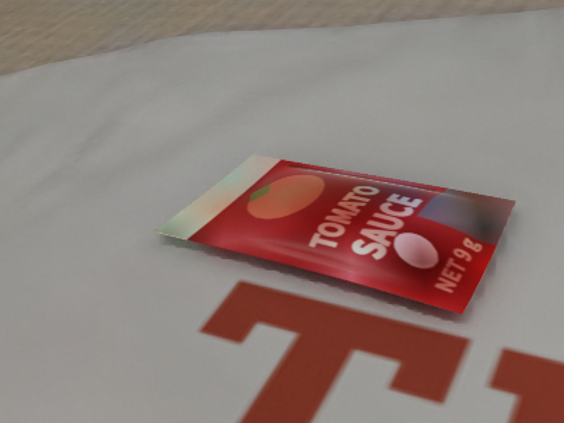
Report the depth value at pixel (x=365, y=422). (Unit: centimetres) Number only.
12.4
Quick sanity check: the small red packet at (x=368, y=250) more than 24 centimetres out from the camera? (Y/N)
N
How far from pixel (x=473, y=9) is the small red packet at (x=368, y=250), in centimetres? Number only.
15.6
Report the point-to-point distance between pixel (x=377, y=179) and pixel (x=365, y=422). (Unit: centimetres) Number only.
6.9
